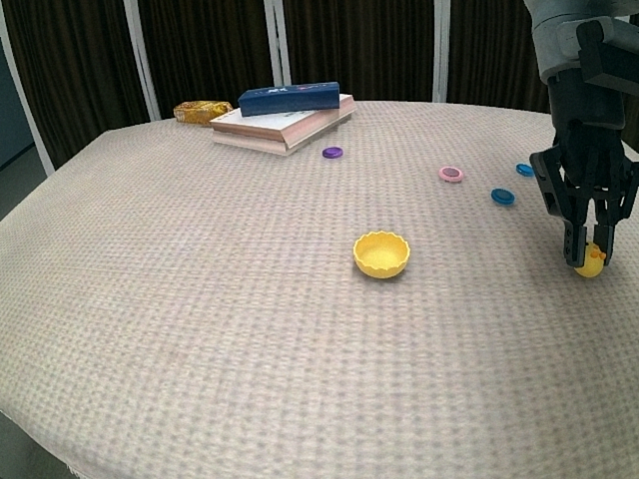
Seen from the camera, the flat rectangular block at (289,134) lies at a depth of 45.0 centimetres.
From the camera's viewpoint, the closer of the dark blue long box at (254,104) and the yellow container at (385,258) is the yellow container.
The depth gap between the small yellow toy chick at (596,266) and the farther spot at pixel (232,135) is 29.1 centimetres.
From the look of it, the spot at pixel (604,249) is 21.9 centimetres from the camera.
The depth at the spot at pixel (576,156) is 21.0 centimetres.
